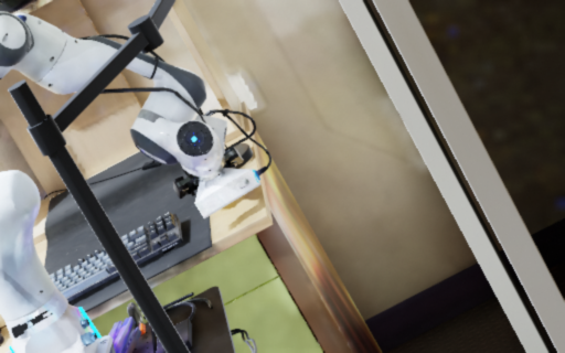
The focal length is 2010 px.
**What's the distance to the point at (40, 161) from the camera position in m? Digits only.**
4.74

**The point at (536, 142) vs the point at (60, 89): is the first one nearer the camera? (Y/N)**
N

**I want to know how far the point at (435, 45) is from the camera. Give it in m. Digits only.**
4.77

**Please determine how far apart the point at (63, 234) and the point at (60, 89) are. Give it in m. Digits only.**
0.76

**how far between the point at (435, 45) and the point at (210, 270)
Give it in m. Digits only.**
0.94

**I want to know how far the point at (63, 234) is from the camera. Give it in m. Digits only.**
4.50

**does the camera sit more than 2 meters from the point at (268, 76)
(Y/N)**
Y

